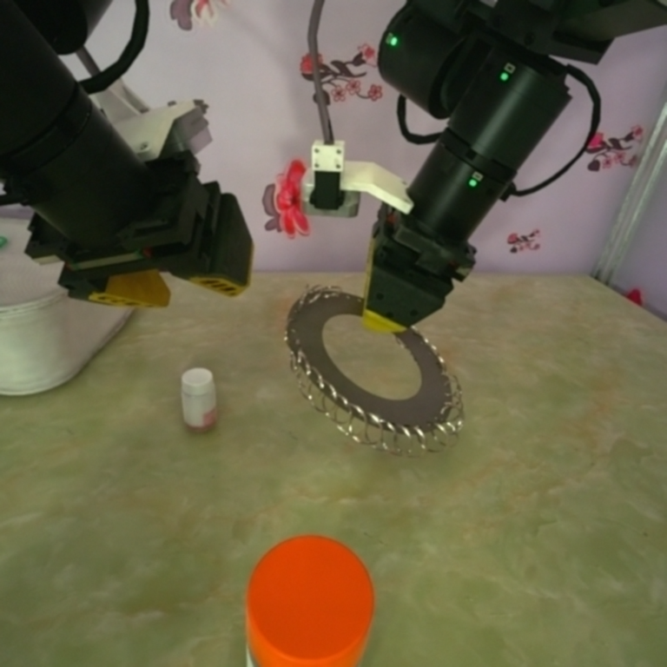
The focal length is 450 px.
| camera range to the grey ring seen at column 371, row 407 | 28.9 cm |
| est. distance the spot at column 476, row 114 to the grey ring seen at column 371, row 407 | 19.0 cm |
| farther item, the small white capped bottle seen at column 206, row 415 vs the spot at column 87, row 111 | the small white capped bottle seen at column 206, row 415 |
| the spot at column 2, row 3 distance from lens | 16.1 cm |
| measured depth of the spot at column 236, row 90 | 60.8 cm |
| range to the spot at column 476, row 114 | 26.7 cm |
| measured distance the small white capped bottle seen at column 206, row 415 to the spot at column 539, row 419 | 33.0 cm |
| estimated depth of the spot at column 535, row 181 | 75.3 cm |
